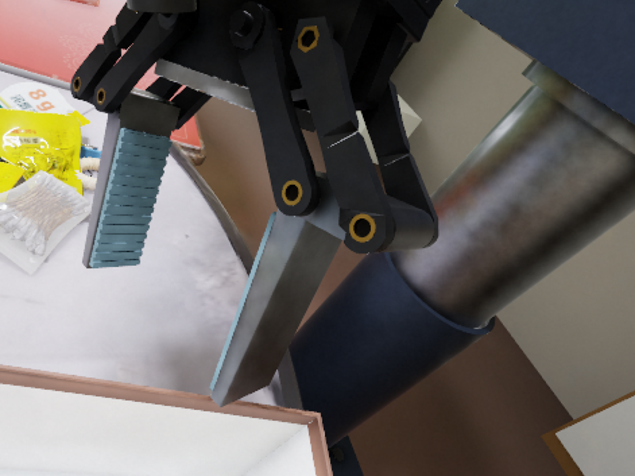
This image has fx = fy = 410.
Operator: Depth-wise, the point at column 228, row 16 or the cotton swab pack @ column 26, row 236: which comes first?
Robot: The point at column 228, row 16, by the look of it.
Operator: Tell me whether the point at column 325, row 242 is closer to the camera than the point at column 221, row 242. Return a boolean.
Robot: true
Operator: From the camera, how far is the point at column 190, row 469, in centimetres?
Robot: 26.4cm from the camera.
